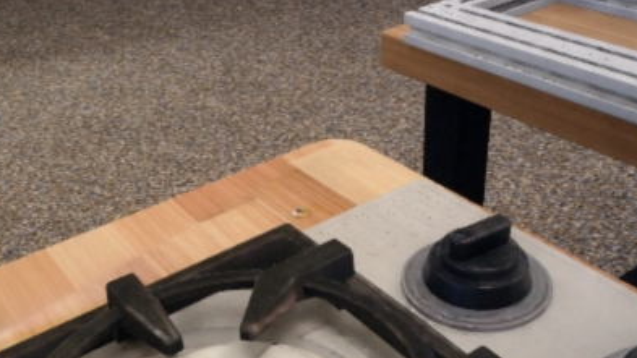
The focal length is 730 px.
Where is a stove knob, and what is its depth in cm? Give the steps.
Position in the image: (478, 255)
Edges: (426, 288), (525, 252)
Size in pixels = sqrt((525 - 426)**2 + (288 - 252)**2) = 105 px
Real size ~ 3.5 cm
Depth = focal length * real size / size in pixels = 730 * 3.5 / 105 = 24.3 cm
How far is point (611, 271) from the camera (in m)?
1.10
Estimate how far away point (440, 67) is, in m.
0.47
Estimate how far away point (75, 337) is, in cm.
21.3
